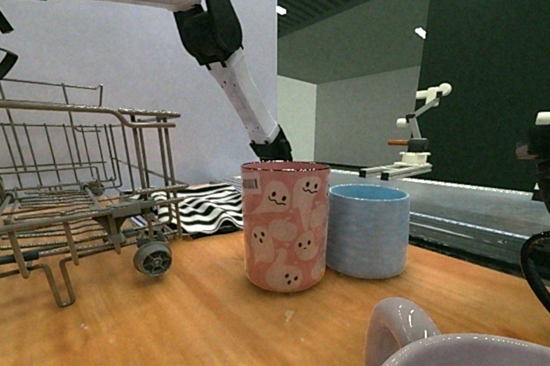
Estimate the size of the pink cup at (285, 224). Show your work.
True size ≈ 14.2 cm
Edges: (285, 160), (285, 292)
Apparent size = 292 - 160 = 132 px
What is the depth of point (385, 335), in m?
0.110
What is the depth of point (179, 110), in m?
0.752
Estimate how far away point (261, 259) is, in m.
0.225
